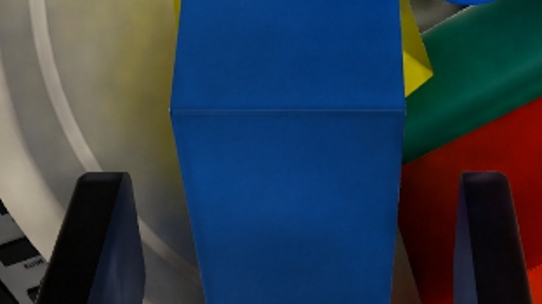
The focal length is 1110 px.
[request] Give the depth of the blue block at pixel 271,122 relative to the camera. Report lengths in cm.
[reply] ~13.7 centimeters.
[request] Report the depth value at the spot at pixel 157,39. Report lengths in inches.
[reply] ~7.8 inches.
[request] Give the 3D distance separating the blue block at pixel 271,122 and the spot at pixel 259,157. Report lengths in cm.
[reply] ~0.7 centimeters.
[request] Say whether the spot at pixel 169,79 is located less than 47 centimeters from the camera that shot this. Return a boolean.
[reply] True
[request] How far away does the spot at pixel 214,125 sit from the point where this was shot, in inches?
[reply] ~5.4 inches.
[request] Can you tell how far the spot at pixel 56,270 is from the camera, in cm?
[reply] ~13.5 centimeters.
